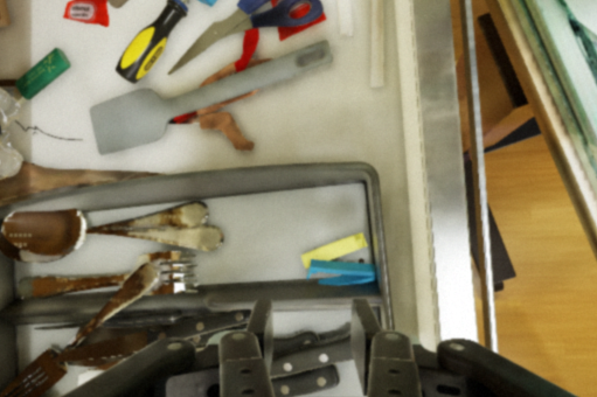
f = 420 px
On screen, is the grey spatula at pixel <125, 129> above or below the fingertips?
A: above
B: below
A: above

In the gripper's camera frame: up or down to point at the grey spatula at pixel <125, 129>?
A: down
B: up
B: up

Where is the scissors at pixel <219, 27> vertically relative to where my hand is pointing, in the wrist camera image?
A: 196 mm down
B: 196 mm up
B: 196 mm up

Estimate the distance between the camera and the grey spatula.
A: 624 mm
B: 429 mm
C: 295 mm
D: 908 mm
B: 429 mm

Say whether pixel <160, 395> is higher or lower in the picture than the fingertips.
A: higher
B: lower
B: lower

